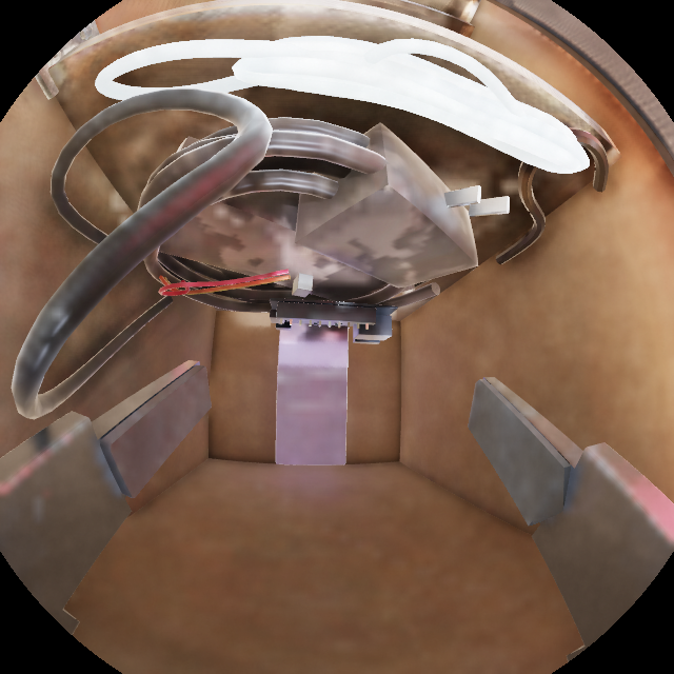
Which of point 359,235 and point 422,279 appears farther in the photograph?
point 422,279

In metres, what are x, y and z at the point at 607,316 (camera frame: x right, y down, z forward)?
(0.107, -0.008, 0.072)

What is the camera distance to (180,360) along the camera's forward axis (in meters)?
0.19

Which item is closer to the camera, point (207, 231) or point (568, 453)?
point (568, 453)

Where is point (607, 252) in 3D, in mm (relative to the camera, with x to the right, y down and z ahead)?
(109, -34, 69)

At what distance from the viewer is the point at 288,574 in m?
0.08

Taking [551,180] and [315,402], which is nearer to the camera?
[551,180]

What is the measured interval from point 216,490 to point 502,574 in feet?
0.61

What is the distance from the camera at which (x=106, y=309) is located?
0.318 ft

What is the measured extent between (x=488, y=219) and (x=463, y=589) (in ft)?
0.54

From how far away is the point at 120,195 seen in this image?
0.09m

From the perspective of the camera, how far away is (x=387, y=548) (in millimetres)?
105

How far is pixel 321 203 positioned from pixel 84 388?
12.0 centimetres

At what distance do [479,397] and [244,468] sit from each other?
0.24m

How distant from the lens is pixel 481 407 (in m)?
0.07

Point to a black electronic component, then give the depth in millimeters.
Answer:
[320, 313], 140 millimeters

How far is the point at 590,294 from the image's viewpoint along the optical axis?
8.0 cm

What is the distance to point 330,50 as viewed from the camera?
0.04 metres
